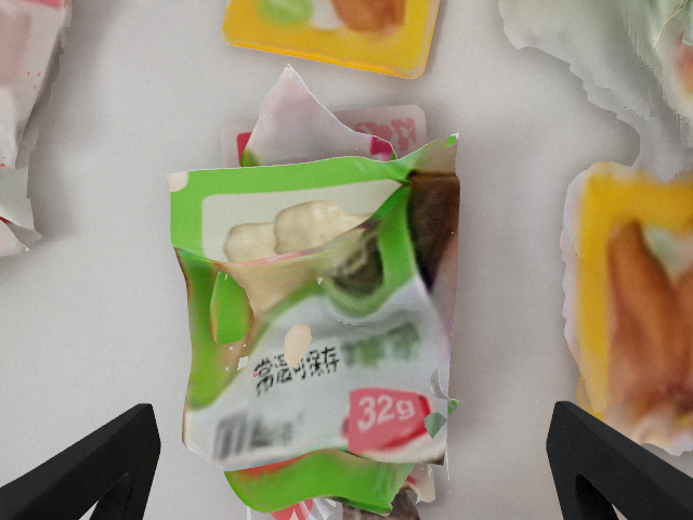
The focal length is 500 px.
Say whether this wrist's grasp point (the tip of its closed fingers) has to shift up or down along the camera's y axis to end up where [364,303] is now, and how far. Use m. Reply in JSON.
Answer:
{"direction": "up", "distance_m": 0.024}

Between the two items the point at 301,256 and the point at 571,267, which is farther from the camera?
the point at 571,267

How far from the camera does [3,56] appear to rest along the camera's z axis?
18.6cm

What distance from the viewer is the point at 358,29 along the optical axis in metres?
0.193

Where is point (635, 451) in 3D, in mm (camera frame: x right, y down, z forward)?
(48, 32, 84)

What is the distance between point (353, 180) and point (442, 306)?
0.159 ft

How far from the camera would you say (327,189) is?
150mm

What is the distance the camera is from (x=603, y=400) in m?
0.174

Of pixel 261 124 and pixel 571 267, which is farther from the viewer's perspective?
pixel 571 267

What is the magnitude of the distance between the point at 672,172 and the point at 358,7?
127 millimetres

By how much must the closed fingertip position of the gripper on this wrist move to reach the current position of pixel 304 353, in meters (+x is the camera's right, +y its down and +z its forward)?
(-0.014, -0.007, 0.049)

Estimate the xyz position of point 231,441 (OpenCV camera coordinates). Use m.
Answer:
(-0.033, 0.053, 0.146)

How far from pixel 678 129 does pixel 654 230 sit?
0.036 metres

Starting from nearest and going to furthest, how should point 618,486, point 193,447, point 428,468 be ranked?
point 618,486 < point 193,447 < point 428,468

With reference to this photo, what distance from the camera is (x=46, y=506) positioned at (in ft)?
0.249

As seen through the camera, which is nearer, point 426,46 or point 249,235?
point 249,235

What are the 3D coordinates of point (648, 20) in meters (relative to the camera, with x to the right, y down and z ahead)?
(0.089, -0.071, 0.148)

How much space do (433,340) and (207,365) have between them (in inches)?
2.83

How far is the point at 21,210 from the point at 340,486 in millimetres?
155

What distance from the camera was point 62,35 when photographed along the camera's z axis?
0.636 feet

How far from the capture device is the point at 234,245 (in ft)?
0.511

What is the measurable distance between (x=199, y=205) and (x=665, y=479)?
0.137 meters

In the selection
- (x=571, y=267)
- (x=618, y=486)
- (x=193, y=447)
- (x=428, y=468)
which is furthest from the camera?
(x=571, y=267)

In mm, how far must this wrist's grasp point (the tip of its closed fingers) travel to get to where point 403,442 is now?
44

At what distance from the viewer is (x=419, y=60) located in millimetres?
192

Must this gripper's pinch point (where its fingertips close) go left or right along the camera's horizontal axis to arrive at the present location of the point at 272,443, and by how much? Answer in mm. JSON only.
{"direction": "left", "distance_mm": 22}

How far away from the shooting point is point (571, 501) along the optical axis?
100 millimetres
